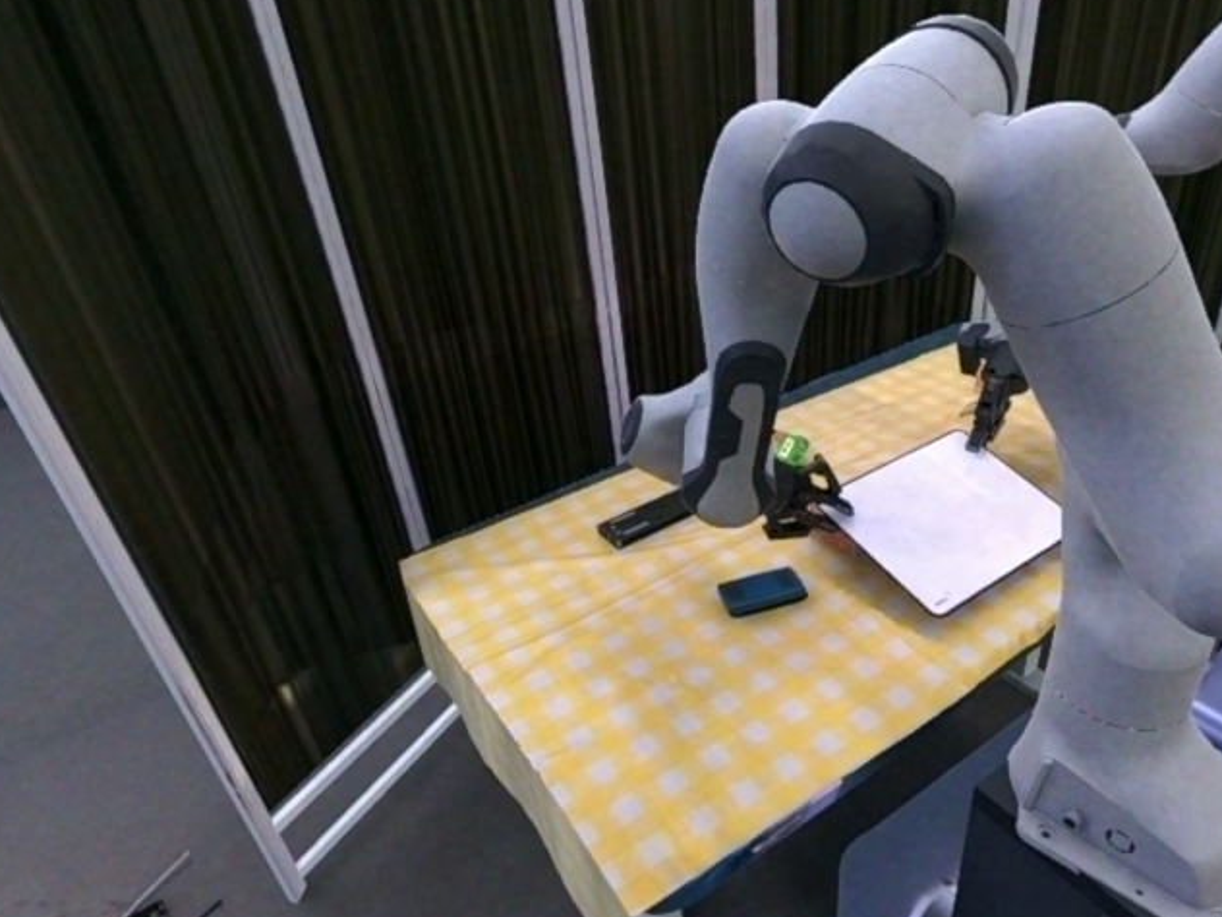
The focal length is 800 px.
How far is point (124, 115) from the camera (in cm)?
105.2
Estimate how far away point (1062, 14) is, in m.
1.567
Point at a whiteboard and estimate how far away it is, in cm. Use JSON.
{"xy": [987, 531], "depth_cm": 107.3}
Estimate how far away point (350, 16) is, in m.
1.251
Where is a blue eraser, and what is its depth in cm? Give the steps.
Pixel: (753, 602)
Edges: (721, 602), (802, 582)
Span in the image = √((802 - 721)² + (602 - 582)²) = 83 px
True span ≈ 11.2 cm
Depth = focal length × true span / span in the image = 800 × 11.2 / 83 = 108.0 cm
